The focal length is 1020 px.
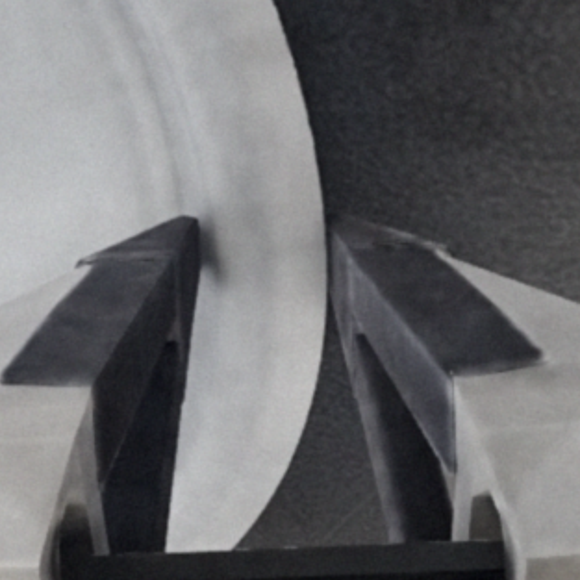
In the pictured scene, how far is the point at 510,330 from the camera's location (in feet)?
0.335

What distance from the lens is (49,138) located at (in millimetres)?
172

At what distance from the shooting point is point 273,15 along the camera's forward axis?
0.135m

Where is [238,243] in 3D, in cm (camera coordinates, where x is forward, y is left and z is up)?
(15.5, 0.8, 0.7)

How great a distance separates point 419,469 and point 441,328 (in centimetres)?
3.0

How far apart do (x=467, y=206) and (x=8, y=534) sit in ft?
0.401

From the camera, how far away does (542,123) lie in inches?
6.72

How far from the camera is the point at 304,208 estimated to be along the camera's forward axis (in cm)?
15.1

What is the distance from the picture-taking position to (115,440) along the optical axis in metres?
0.101

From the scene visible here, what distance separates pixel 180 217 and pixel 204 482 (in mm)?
54

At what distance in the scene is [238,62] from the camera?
0.451 ft

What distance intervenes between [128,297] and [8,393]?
0.094ft

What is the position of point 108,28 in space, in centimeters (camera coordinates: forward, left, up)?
(15.7, 2.8, 4.0)

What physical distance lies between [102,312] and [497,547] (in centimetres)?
4.9

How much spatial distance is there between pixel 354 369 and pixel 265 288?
0.021 meters

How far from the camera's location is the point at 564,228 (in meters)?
0.181

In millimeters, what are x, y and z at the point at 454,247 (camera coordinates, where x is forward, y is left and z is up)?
(188, -30, 8)

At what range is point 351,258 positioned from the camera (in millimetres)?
138
